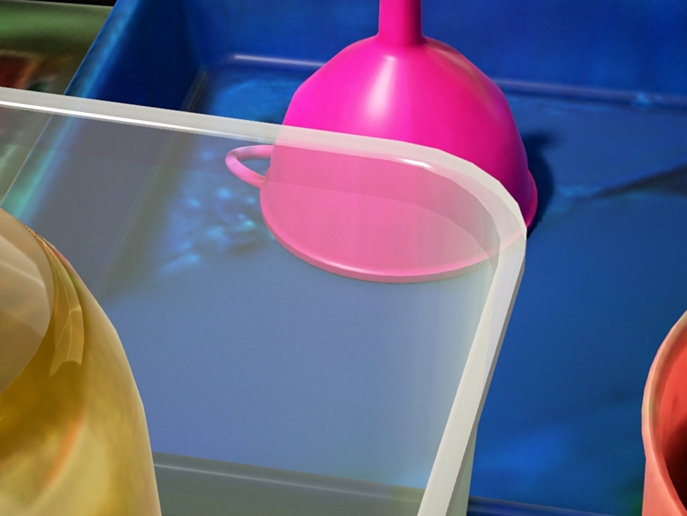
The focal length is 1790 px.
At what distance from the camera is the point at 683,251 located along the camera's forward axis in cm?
40.1

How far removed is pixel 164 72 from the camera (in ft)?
1.443

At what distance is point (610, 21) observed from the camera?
44.7 cm

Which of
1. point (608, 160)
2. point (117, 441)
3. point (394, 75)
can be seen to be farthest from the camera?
point (608, 160)

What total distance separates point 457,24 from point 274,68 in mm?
49

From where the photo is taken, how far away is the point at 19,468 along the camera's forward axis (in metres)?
0.165

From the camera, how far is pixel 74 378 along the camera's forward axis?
0.173 metres

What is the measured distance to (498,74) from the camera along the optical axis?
45.5 centimetres

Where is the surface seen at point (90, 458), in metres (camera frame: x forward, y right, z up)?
(0.173, -0.024, -0.019)

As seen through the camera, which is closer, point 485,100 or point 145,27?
point 485,100

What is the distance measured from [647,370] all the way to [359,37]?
13.4cm

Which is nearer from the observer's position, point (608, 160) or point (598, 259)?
point (598, 259)

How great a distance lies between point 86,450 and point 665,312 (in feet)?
0.756

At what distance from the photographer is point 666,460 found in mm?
226

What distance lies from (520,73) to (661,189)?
0.055m

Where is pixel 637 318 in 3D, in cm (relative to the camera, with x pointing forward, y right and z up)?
(38.2, 6.3, -1.3)

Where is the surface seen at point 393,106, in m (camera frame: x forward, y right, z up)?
(0.384, 0.011, 0.032)

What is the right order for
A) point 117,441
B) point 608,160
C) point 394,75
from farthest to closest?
point 608,160
point 394,75
point 117,441

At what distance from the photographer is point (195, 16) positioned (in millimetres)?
460

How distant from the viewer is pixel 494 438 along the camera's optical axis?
35.2 cm

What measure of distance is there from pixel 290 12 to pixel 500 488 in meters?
0.167

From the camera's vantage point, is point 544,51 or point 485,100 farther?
point 544,51

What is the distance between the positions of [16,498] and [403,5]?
0.234 m
